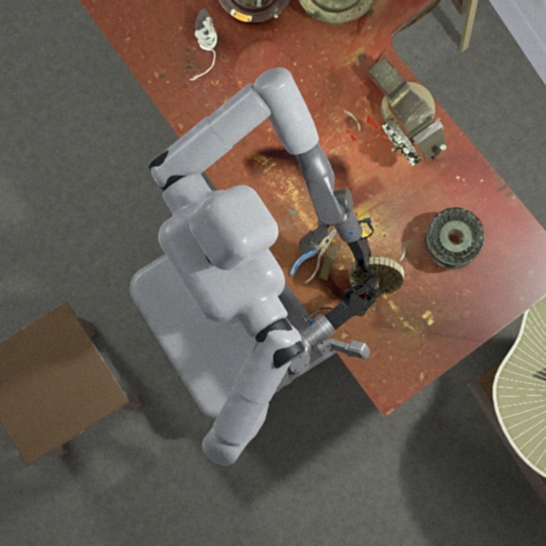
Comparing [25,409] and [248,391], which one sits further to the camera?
[25,409]

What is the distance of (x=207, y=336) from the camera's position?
488.5cm

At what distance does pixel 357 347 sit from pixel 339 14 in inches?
33.90

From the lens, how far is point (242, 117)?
3836 millimetres

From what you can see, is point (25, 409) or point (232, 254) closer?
point (232, 254)

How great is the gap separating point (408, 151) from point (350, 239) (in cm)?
28.6

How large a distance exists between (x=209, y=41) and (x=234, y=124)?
2.040 feet

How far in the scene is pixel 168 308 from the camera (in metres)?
4.90

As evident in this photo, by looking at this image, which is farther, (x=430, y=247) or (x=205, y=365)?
(x=205, y=365)

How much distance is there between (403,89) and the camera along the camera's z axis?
4302mm

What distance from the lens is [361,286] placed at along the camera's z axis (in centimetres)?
421.5

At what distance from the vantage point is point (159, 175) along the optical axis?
3.89m

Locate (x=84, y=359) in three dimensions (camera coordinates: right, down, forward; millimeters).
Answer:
(-506, 232, 4697)

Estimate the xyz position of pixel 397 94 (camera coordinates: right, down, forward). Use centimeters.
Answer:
(30.7, -43.8, 430.3)

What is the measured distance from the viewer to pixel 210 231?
3.65 meters

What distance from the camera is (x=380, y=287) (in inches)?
167.97

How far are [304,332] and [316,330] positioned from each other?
1.06 inches
